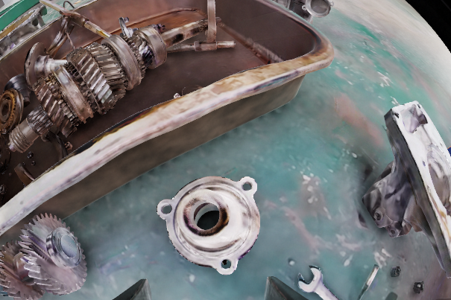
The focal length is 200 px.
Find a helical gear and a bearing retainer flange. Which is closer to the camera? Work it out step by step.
Helical gear: at (19, 274), depth ≈ 13.2 cm
Bearing retainer flange: at (208, 249), depth ≈ 15.3 cm
Compare the depths: 13.2 < 15.3
Answer: helical gear
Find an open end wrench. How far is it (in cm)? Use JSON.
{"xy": [320, 290], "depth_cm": 17.4}
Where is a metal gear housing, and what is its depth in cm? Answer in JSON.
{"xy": [429, 181], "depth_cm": 10.6}
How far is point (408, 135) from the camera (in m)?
0.124
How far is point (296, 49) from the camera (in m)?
0.243
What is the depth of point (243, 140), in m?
0.254
